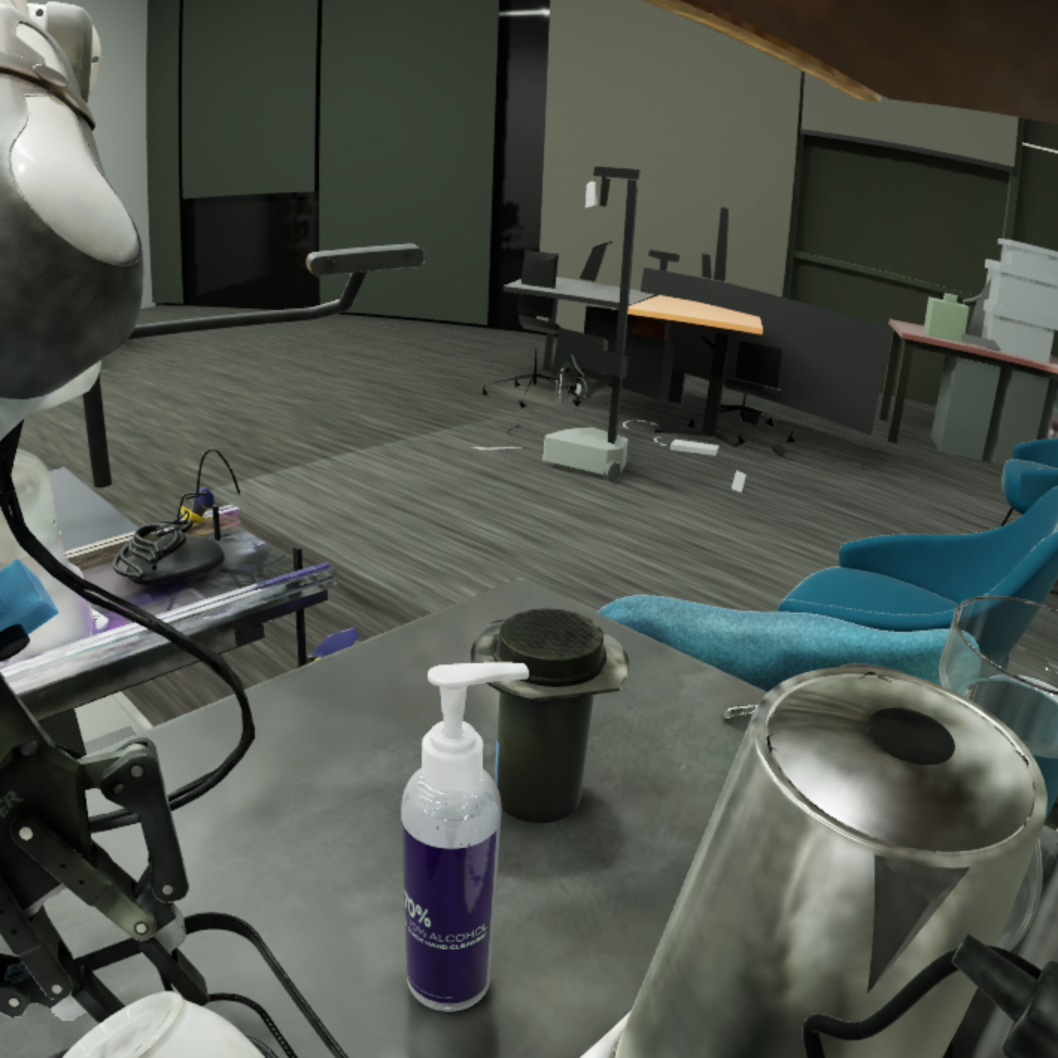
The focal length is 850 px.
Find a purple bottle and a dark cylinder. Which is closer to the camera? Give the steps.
Purple bottle: at (443, 909), depth ≈ 39.2 cm
Dark cylinder: at (546, 772), depth ≈ 55.7 cm
Depths: 39.2 < 55.7
Closer to the camera: purple bottle
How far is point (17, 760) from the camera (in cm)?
26.7
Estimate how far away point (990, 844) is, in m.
0.229
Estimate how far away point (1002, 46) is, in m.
0.276
